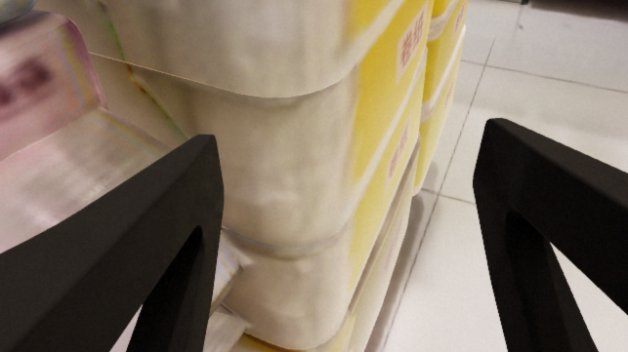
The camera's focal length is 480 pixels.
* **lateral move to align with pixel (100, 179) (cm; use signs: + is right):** -11
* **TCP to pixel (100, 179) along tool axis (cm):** 11
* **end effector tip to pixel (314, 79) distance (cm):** 17
